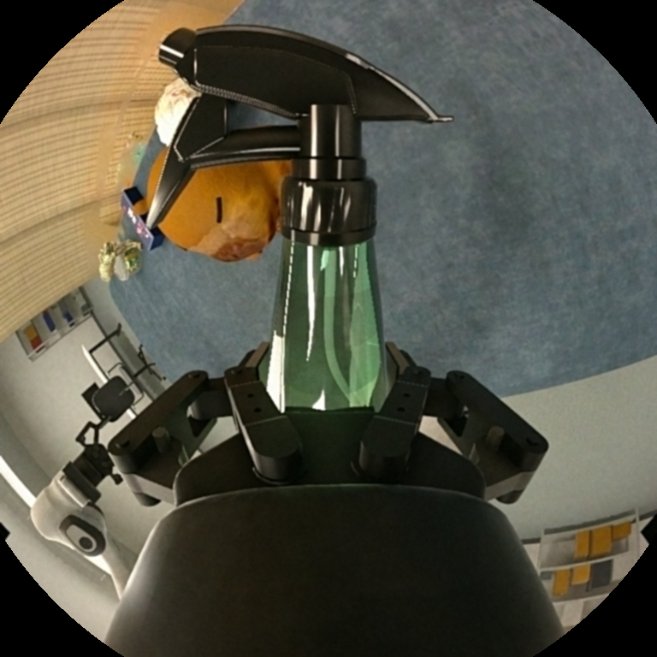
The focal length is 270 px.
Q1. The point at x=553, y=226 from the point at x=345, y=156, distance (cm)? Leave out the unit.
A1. 27.4

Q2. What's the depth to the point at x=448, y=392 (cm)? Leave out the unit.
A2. 10.3

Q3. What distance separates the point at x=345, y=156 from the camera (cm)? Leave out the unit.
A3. 6.2

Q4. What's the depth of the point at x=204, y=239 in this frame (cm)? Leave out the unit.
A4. 19.0

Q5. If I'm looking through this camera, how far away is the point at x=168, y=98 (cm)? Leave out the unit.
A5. 19.3

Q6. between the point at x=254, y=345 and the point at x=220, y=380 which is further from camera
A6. point at x=254, y=345

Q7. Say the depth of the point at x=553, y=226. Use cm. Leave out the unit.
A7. 19.5

